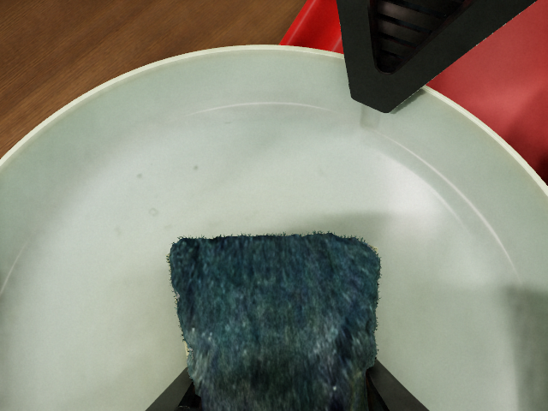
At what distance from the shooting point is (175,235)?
4.73 inches

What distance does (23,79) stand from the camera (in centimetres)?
19.8

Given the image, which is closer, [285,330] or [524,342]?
[285,330]

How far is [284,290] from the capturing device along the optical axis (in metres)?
0.08

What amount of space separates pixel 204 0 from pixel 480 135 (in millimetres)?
160

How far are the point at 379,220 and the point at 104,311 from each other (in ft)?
0.30

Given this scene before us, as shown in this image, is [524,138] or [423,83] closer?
[423,83]

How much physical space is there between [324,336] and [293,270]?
16 mm

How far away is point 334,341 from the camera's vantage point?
0.258 feet

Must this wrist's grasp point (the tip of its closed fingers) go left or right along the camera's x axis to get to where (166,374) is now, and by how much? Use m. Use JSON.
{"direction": "left", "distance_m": 0.034}

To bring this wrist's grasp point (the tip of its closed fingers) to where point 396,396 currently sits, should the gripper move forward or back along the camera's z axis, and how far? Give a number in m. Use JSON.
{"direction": "back", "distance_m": 0.021}

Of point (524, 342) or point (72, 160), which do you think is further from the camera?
point (72, 160)

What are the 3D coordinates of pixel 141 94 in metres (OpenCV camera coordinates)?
(-0.045, -0.038, 0.124)

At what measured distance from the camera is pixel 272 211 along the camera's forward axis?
4.77 inches

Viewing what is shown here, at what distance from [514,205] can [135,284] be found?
11.8 centimetres

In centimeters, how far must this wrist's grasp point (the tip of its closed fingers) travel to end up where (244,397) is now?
1.5

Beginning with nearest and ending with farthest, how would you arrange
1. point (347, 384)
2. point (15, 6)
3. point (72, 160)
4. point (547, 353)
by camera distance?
1. point (347, 384)
2. point (547, 353)
3. point (72, 160)
4. point (15, 6)

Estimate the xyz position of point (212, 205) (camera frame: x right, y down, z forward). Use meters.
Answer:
(-0.021, 0.000, 0.123)

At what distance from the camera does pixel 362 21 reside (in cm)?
9.7

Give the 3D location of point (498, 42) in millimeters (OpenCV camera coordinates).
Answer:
(92, -67, 149)

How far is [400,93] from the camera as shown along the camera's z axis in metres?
0.11

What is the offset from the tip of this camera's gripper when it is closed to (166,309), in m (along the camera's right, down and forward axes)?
(-0.036, -0.011, 0.025)

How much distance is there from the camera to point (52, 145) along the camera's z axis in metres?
0.12

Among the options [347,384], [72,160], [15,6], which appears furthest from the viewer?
[15,6]

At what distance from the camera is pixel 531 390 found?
10.0 cm

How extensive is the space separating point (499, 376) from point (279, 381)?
0.07 metres

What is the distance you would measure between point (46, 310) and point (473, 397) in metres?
0.13
